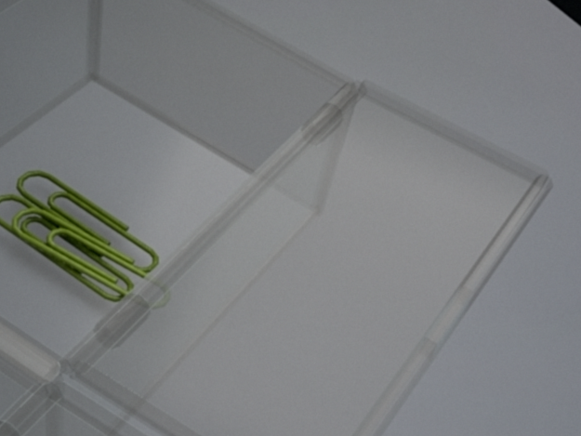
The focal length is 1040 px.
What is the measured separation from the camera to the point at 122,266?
0.186 meters

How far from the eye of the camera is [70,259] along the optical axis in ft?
0.605

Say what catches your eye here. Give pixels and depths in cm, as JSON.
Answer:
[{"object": "green clip", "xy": [118, 257], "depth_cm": 18.7}]

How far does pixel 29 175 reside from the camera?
19.9cm

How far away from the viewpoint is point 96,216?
0.195m

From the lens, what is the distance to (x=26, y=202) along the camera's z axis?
0.194 metres

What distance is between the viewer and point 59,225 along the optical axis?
192 mm

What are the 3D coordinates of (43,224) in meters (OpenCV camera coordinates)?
(-0.045, 0.001, 0.192)

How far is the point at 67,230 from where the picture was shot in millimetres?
189

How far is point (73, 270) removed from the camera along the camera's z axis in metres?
0.185
